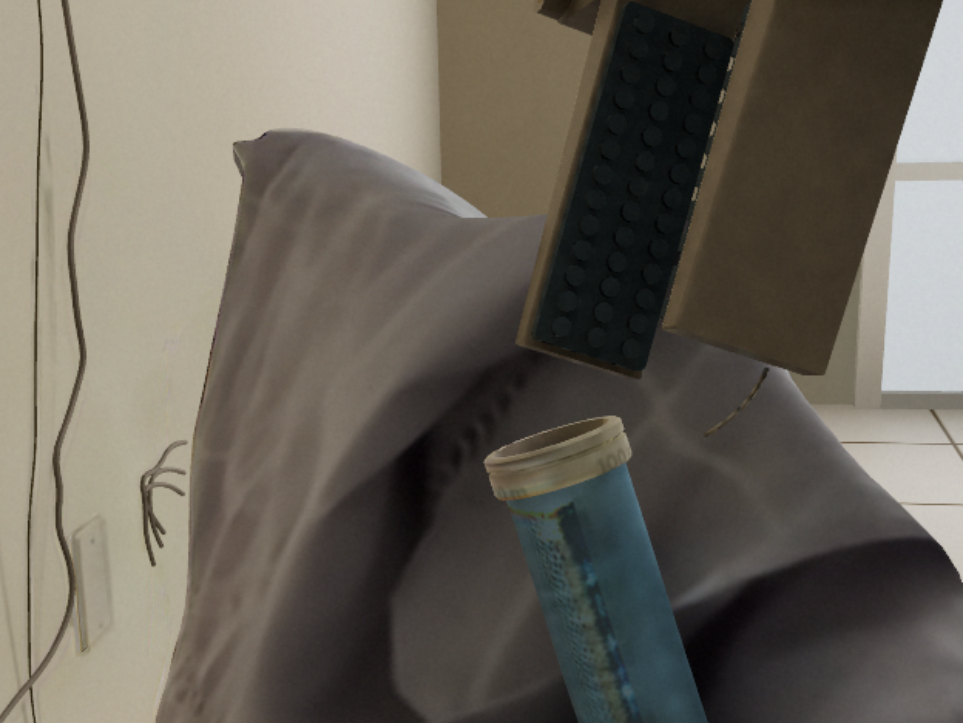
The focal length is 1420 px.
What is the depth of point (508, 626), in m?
0.237
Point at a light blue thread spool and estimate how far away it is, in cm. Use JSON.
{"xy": [599, 507], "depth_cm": 19.3}
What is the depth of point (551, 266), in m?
0.219
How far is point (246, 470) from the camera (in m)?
0.421
